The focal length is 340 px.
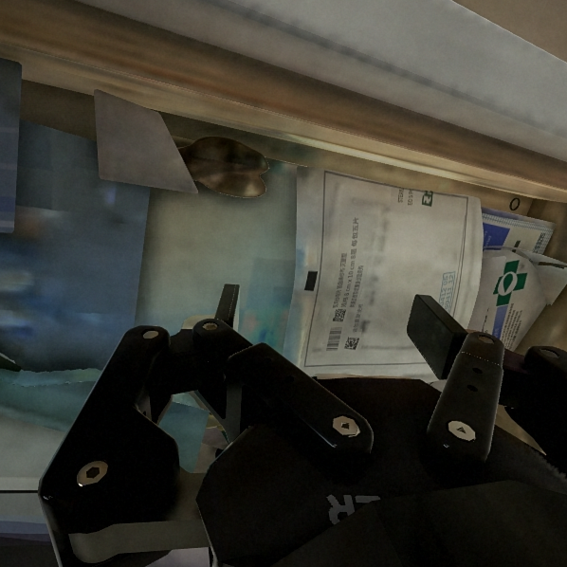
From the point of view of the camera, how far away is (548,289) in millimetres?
281

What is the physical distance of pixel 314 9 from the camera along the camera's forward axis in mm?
77

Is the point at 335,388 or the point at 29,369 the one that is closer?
the point at 335,388

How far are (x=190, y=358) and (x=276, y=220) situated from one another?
4.06 inches

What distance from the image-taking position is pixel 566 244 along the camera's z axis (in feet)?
0.924

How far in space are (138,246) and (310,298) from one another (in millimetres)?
87

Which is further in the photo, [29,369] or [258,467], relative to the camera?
[29,369]

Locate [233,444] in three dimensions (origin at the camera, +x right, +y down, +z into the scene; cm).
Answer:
(-1.1, 3.5, 7.4)

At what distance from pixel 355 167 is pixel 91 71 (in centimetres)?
16.7

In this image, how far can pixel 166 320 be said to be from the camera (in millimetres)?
186

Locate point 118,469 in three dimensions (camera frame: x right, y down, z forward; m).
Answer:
(-0.031, 0.035, 0.063)

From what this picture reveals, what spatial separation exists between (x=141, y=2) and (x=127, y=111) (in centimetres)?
5.3

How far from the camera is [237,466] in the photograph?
6.9cm

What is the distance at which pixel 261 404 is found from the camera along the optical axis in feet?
0.331

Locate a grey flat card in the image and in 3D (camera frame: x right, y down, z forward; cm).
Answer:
(129, 146), at (-6.1, -5.4, 13.3)

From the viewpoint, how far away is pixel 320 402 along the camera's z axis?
7.8cm

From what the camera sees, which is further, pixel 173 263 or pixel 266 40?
pixel 173 263

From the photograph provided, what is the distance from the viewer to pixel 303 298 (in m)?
0.169
